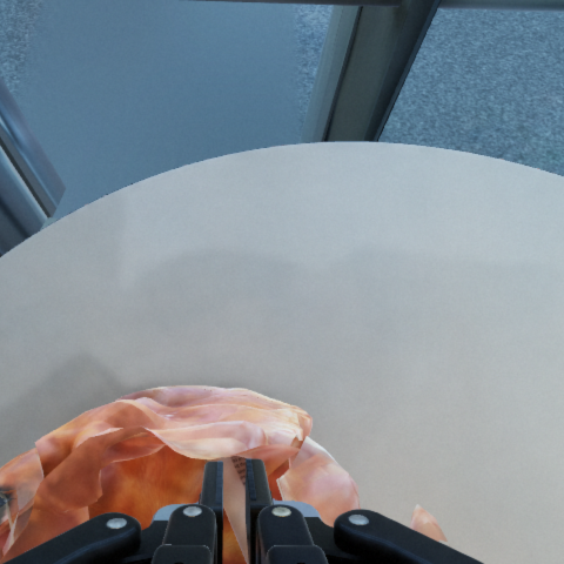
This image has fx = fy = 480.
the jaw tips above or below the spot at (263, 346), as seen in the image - Below.
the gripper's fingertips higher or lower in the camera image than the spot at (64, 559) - Higher.
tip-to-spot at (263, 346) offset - 26 mm right, 22 mm up, 206 mm forward.
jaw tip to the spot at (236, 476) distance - 137 mm.
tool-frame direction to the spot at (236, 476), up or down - Down.
